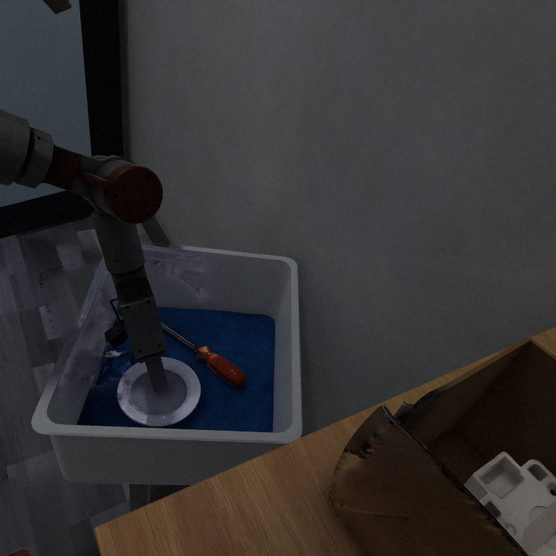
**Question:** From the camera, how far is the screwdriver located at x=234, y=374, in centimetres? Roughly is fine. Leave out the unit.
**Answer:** 81

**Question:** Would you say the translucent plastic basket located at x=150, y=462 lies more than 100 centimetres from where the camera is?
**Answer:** No.

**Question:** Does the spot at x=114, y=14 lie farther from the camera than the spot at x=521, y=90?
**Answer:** Yes.

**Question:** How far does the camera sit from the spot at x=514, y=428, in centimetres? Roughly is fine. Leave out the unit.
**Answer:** 31

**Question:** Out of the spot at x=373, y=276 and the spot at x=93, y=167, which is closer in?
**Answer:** spot at x=93, y=167

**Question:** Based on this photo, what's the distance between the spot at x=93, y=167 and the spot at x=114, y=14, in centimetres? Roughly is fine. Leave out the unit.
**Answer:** 102

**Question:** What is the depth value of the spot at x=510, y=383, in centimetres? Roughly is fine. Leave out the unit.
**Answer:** 30

